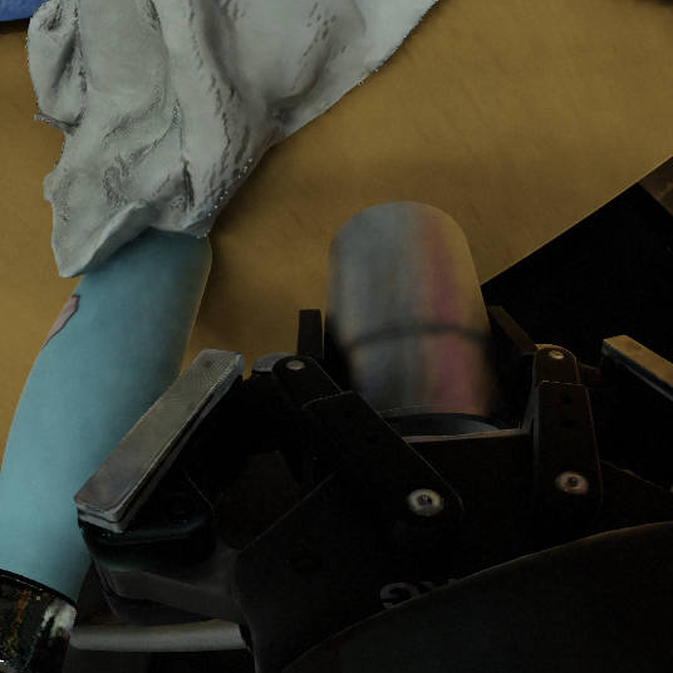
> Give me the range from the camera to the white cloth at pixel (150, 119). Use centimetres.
21.5 cm.
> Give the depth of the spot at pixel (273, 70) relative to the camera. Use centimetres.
20.4 cm.
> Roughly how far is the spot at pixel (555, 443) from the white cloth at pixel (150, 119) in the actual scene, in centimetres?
22.1 cm.
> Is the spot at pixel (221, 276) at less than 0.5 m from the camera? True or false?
True.
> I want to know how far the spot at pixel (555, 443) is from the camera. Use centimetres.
8.7 cm.
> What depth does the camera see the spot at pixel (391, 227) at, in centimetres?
15.8 cm.
